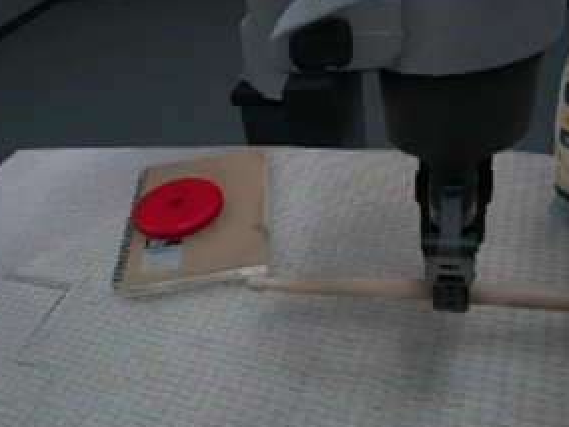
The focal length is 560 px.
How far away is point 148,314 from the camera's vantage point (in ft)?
1.57

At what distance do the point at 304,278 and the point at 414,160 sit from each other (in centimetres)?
25.4

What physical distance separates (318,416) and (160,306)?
182 mm

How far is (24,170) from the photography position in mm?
745

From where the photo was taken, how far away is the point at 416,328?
426 mm

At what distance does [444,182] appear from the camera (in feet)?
0.96

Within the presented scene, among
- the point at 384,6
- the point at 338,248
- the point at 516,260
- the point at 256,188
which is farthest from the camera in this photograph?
the point at 256,188

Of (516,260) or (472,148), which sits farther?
(516,260)

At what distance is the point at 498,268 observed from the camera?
1.525 feet

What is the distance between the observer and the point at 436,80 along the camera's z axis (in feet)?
0.86

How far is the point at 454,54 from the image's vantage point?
24.7 centimetres

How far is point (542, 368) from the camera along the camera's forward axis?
38.5 centimetres

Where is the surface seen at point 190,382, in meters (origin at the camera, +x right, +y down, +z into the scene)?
(-0.072, 0.130, 0.413)

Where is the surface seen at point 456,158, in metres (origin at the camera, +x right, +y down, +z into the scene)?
(0.082, -0.026, 0.282)

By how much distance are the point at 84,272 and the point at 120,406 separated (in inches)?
7.12

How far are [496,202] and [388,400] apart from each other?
0.779ft

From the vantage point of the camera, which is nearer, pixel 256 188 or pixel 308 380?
pixel 308 380
